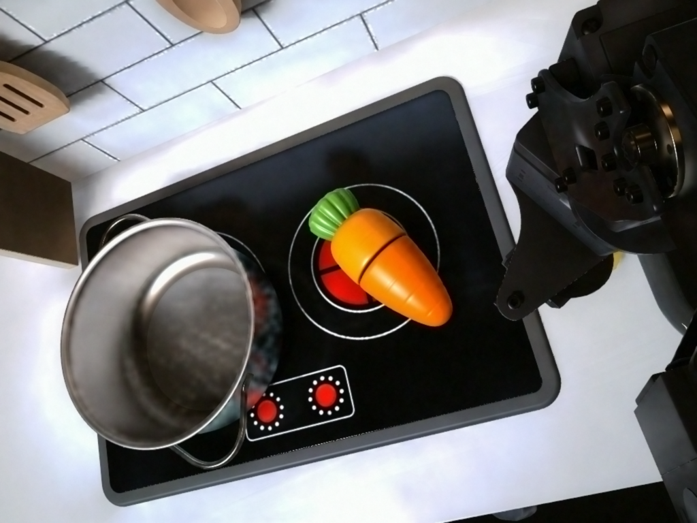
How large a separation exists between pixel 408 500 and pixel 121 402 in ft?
0.567

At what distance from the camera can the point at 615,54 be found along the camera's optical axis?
4.81 inches

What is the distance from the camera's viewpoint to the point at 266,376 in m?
0.308

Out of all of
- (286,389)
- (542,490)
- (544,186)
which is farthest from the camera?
(286,389)

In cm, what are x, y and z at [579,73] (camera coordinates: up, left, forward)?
(4.4, -5.4, 13.1)

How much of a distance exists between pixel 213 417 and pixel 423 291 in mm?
120

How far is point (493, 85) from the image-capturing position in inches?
12.66

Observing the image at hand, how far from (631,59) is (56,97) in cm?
27.8

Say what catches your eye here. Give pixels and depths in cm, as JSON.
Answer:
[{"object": "pot", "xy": [131, 338], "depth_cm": 35.8}, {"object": "carrot", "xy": [423, 288], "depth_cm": 27.7}]

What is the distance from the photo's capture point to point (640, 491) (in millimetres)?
729

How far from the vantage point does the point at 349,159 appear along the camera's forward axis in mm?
338

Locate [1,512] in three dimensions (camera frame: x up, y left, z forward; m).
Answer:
(-0.166, 0.230, 0.374)

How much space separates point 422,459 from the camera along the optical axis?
0.292 m

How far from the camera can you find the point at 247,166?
36.2cm

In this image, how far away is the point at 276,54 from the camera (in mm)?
334

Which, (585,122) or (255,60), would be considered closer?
(585,122)

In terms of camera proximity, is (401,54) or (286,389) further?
(401,54)

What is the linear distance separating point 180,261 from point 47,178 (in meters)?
0.123
